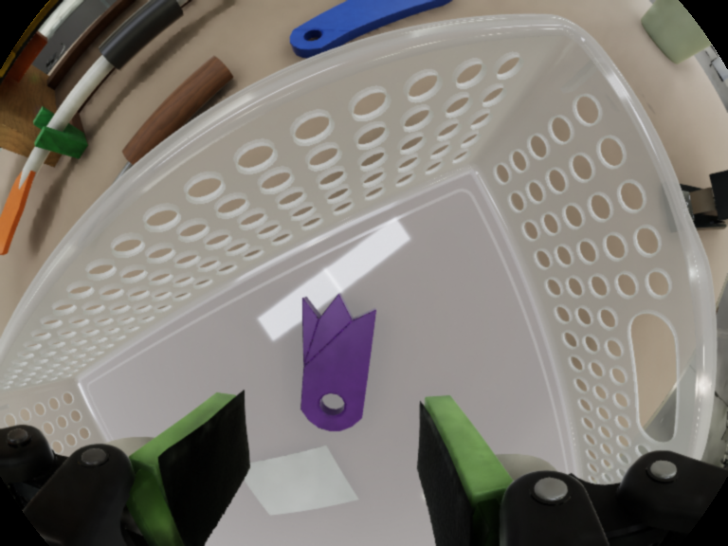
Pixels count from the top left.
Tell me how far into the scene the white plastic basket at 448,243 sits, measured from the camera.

4.3 inches

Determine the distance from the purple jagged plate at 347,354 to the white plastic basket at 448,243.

2.3 inches

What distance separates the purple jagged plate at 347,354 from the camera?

4.0 inches

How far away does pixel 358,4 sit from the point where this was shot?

4.2 inches

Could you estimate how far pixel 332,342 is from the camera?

4.0 inches

